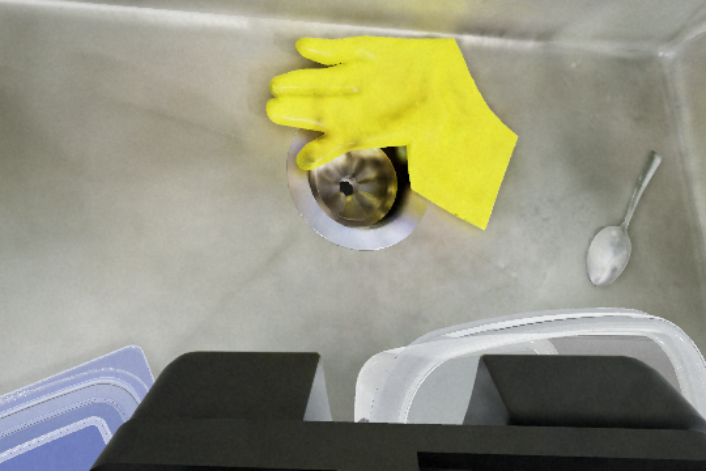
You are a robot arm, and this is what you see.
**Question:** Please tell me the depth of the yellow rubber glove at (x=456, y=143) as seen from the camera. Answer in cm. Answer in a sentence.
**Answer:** The depth of the yellow rubber glove at (x=456, y=143) is 32.7 centimetres.

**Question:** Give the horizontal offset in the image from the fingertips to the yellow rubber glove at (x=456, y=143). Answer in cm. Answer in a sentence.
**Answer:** Centering the tool tip on the yellow rubber glove at (x=456, y=143) calls for a sideways translation of 6.7 centimetres right.

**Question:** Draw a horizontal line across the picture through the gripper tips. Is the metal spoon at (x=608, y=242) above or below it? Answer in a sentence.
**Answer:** In the picture, the metal spoon at (x=608, y=242) is above the gripper tips.

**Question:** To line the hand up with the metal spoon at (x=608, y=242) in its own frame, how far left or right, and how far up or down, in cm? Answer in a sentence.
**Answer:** The in-plane displacement from the gripper axis to the metal spoon at (x=608, y=242) amounts to 21.2 centimetres right and 2.0 centimetres down.

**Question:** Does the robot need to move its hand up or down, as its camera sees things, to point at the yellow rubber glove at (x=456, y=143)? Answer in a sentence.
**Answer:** From the wrist cam's viewpoint, getting the tool on the yellow rubber glove at (x=456, y=143) means going up.

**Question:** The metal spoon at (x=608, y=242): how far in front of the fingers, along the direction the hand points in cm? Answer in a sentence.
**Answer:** Along the tool axis, the metal spoon at (x=608, y=242) sits beyond the tool tip by 22.9 centimetres.

